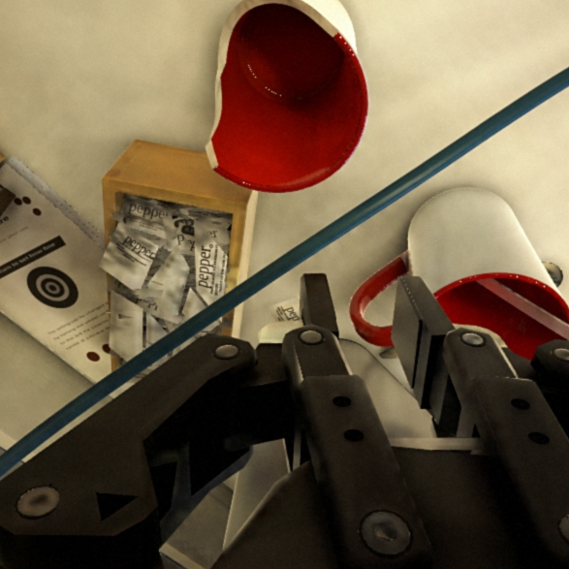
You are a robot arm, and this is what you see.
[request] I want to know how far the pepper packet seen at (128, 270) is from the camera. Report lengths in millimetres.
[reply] Approximately 369 mm
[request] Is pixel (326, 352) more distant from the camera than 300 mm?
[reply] No
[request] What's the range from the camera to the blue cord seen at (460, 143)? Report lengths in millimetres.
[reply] Approximately 272 mm
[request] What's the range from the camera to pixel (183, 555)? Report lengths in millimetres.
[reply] Approximately 543 mm
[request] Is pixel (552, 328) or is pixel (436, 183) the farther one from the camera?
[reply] Pixel (436, 183)
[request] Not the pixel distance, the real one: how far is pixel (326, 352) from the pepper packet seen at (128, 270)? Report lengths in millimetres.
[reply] Approximately 275 mm
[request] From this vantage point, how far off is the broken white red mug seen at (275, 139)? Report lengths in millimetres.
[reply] Approximately 319 mm
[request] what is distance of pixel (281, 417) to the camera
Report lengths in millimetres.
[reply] Approximately 122 mm
